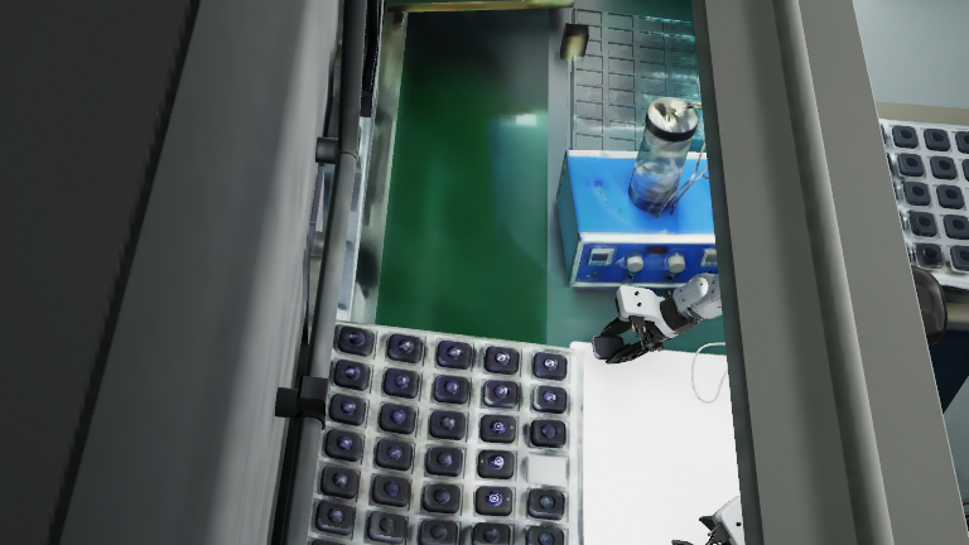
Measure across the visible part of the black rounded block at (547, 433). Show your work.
Real size ≈ 5.0 cm
Edges: (529, 433), (566, 433)
Size in the image = 566 - 529 = 37 px
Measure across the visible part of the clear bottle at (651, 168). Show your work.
Real size ≈ 7.4 cm
Edges: (634, 164), (681, 177)
Size in the image = √((681 - 634)² + (177 - 164)²) = 49 px
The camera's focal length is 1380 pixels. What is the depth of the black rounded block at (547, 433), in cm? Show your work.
Depth = focal length × real size / size in the image = 1380 × 5.0 / 37 = 186.5 cm
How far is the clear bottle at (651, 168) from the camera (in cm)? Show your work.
Depth = focal length × real size / size in the image = 1380 × 7.4 / 49 = 208.4 cm
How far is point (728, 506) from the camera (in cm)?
170.5
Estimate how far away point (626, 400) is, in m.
2.078
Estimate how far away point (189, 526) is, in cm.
100.1
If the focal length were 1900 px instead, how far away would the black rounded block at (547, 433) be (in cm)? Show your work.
Depth = focal length × real size / size in the image = 1900 × 5.0 / 37 = 256.8 cm
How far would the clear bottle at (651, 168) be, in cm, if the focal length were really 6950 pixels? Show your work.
Depth = focal length × real size / size in the image = 6950 × 7.4 / 49 = 1049.6 cm
